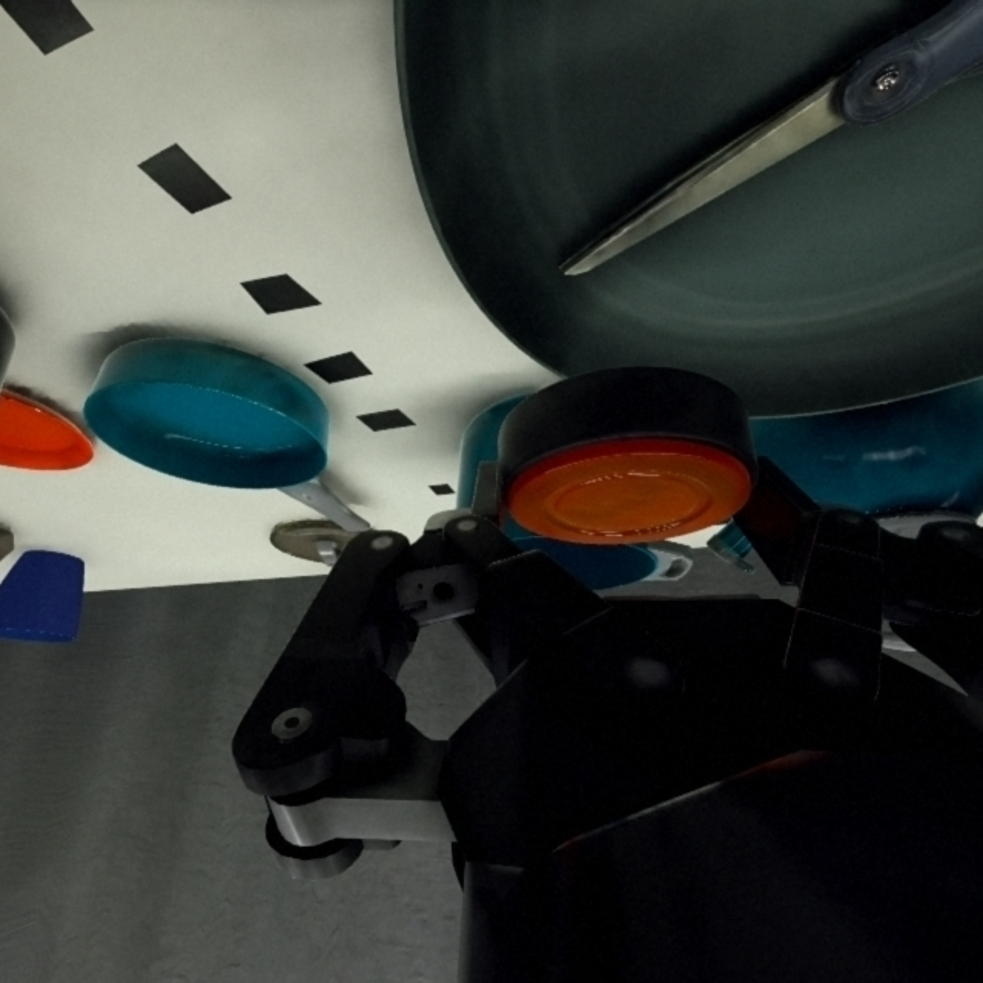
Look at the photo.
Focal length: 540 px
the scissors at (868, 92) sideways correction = right: 5.5 cm
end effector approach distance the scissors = 0.9 cm
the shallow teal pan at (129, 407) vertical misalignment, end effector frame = down: 1.6 cm
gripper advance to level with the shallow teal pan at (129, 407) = 11.9 cm
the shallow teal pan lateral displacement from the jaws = left: 24.1 cm
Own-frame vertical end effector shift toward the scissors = up
